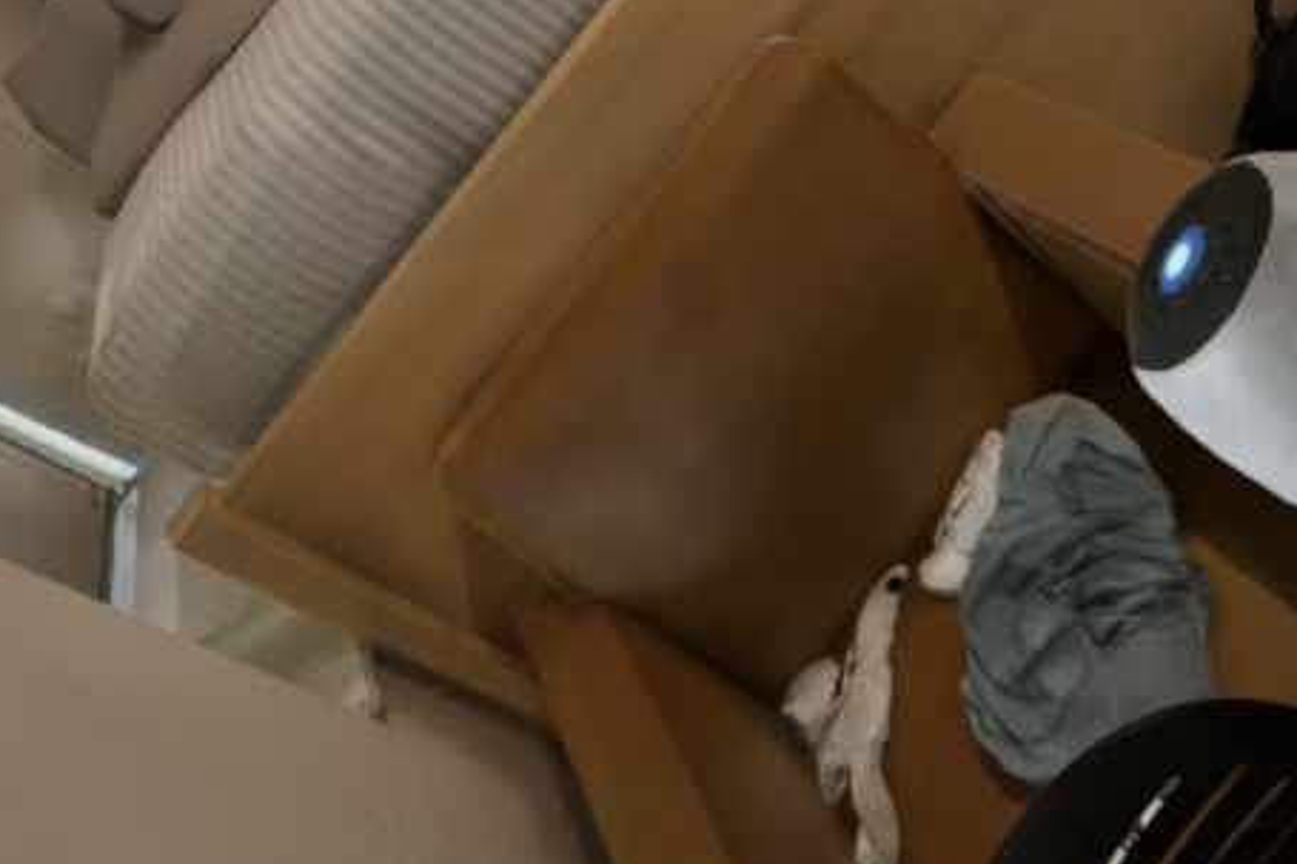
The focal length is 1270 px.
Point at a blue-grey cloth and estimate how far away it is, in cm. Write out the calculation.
Pixel: (1078, 657)
Opposite edges: (962, 627), (1182, 532)
Apparent size = √((1182 - 962)² + (627 - 532)²) = 240 px
Physical size ≈ 21.7 cm
Distance from the camera = focal length × physical size / apparent size = 1270 × 21.7 / 240 = 114.8 cm
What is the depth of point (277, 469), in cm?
135.2
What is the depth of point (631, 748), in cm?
116.3
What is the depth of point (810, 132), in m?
1.22
